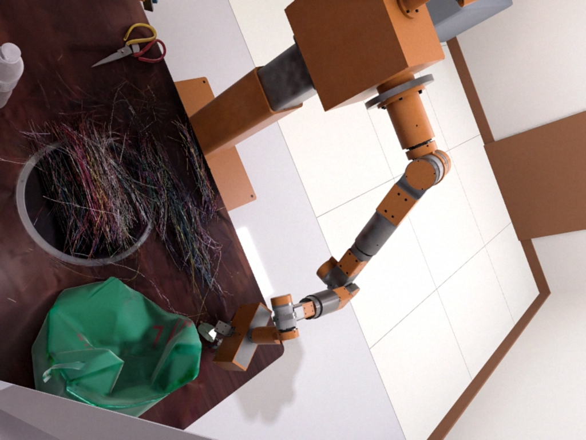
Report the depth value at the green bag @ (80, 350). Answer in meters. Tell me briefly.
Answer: The camera depth at the green bag @ (80, 350) is 0.93 m.
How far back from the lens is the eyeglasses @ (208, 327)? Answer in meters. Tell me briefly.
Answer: The eyeglasses @ (208, 327) appear at a camera distance of 1.27 m.
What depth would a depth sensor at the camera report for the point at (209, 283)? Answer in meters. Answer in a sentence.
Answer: From the lens, the point at (209, 283) is about 1.30 m away.
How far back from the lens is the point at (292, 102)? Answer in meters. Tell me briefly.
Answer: The depth of the point at (292, 102) is 1.34 m.
